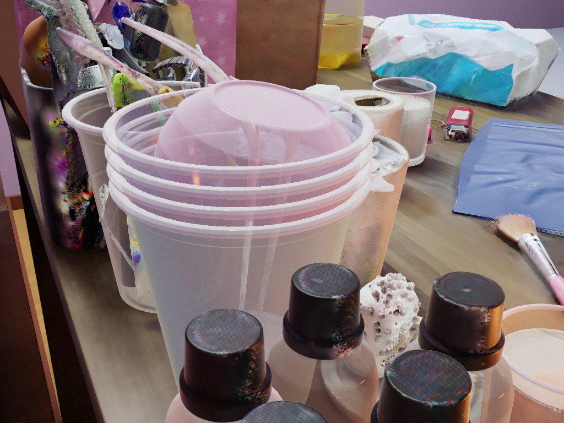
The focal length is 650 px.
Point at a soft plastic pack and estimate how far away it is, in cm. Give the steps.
Position in the image: (408, 41)
Edge pixels: (369, 39), (546, 74)
Size in pixels = √((546 − 369)² + (74 − 39)²) = 180 px
True size ≈ 20.4 cm
Distance from the camera = focal length × true size / size in pixels = 650 × 20.4 / 180 = 73.7 cm
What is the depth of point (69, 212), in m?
0.397
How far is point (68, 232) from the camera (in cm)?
40.4
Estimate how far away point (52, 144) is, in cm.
37.9
